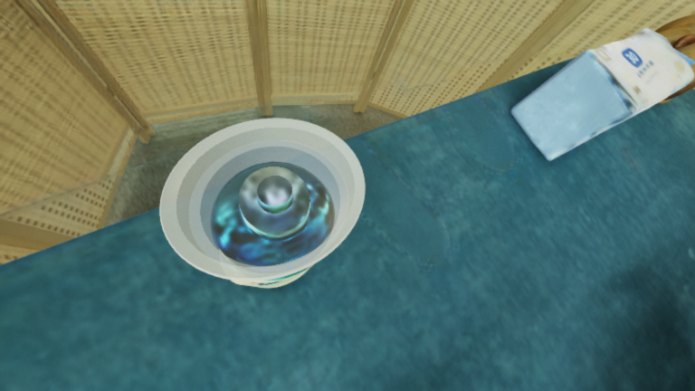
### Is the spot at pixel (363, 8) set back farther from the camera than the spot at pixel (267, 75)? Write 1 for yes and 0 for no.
0

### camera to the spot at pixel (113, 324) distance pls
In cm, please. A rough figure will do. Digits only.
16

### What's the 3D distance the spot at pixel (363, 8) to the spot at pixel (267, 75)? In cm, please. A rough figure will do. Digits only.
43

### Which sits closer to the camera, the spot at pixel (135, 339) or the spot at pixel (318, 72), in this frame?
spot at pixel (135, 339)

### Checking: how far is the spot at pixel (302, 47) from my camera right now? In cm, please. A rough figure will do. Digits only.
88

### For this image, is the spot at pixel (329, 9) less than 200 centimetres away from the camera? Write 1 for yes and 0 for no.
1

